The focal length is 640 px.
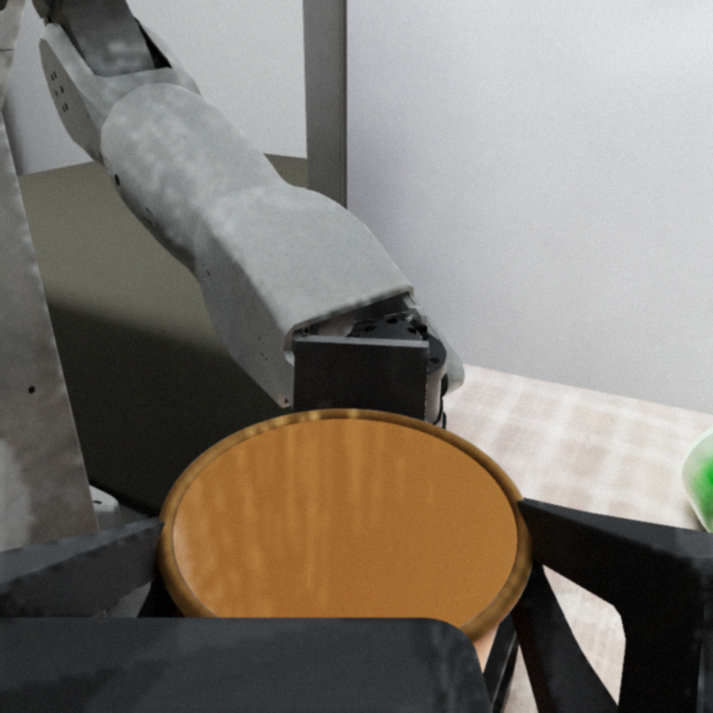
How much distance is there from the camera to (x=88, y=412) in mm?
1110

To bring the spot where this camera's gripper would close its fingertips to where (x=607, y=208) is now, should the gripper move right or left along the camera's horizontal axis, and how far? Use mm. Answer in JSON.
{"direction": "right", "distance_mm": 196}

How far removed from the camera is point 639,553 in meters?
0.08

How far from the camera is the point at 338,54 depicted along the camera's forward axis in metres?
0.56

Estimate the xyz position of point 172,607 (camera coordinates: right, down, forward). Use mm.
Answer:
(-36, 50, 126)

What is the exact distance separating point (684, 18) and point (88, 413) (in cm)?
102.3

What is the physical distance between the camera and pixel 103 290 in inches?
39.28

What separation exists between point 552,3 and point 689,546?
48.4 centimetres

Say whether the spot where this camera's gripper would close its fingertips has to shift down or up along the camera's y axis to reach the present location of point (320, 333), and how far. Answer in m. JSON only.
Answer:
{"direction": "up", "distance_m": 0.053}

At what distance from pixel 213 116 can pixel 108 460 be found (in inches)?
33.14

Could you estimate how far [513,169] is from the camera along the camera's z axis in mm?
520

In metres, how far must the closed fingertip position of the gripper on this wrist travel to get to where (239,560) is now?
0.03

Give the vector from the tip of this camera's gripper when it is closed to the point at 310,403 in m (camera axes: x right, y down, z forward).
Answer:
(-0.013, -0.024, 0.059)

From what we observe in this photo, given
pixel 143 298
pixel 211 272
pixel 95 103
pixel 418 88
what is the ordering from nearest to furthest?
pixel 211 272 < pixel 95 103 < pixel 418 88 < pixel 143 298

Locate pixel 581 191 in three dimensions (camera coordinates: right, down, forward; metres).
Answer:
(0.176, -0.129, 0.499)

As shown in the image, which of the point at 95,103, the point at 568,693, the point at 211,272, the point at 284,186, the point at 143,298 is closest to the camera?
the point at 568,693

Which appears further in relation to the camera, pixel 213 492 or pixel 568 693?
pixel 213 492

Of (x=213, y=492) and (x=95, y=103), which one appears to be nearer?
(x=213, y=492)

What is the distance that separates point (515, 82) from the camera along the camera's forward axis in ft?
1.62

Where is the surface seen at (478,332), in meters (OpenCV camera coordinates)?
(0.114, -0.022, 0.597)

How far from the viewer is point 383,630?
0.205 ft

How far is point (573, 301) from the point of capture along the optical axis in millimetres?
537

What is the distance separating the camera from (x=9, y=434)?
341 millimetres

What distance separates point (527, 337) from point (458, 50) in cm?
24.6

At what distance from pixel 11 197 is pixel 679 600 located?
0.33 metres

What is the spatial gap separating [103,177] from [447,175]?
1.43 meters
